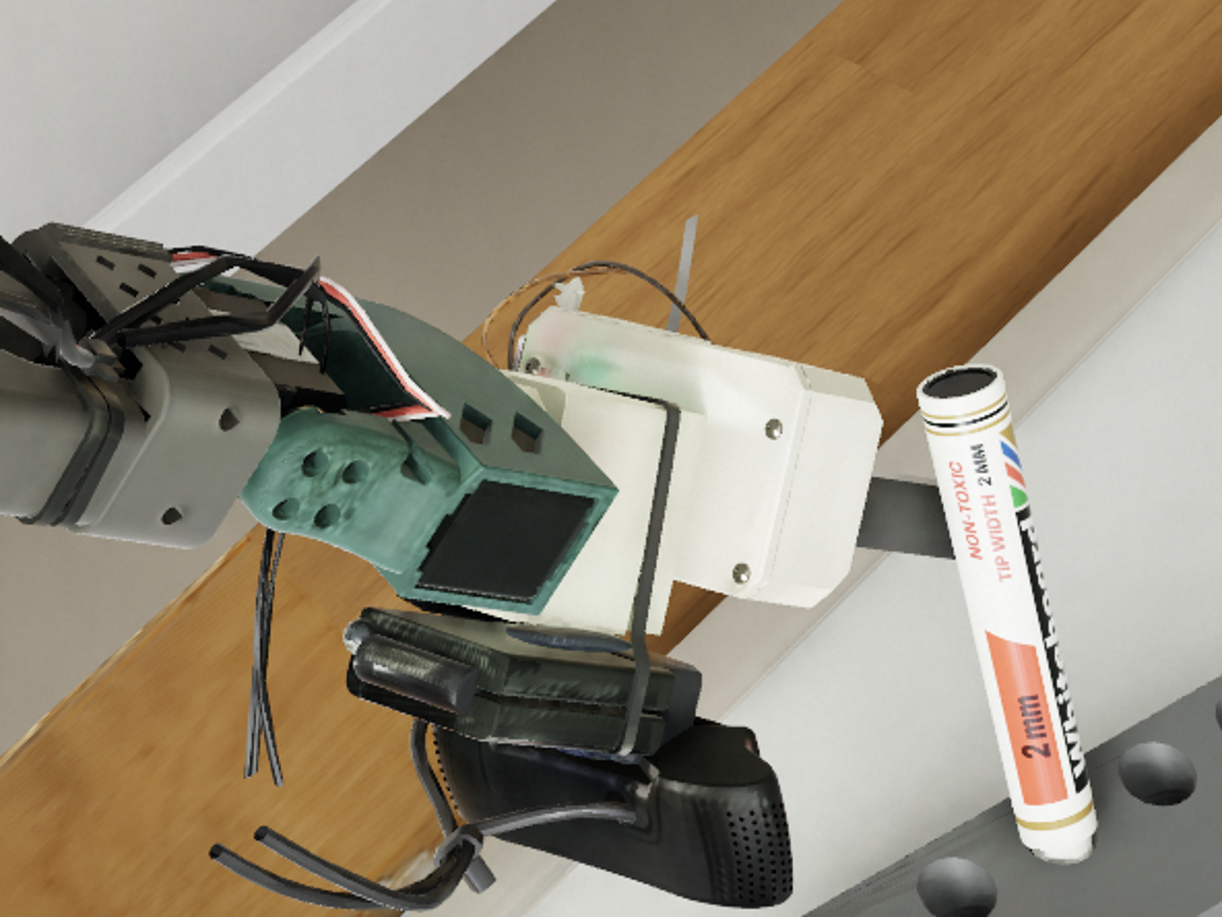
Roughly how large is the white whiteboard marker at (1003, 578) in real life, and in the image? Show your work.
Actual size: about 10.8 cm
Opposite edges: (955, 367), (1070, 863)
Size in the image = sqrt((1070 - 955)^2 + (863 - 367)^2) = 509 px
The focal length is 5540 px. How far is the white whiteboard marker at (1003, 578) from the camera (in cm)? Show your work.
Distance from the camera = focal length * actual size / size in the image = 5540 * 10.8 / 509 = 117.5 cm
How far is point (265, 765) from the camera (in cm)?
118.8
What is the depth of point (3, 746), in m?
2.14
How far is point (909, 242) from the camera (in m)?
1.31
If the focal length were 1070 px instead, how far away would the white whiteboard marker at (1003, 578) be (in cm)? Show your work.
Distance from the camera = focal length * actual size / size in the image = 1070 * 10.8 / 509 = 22.7 cm
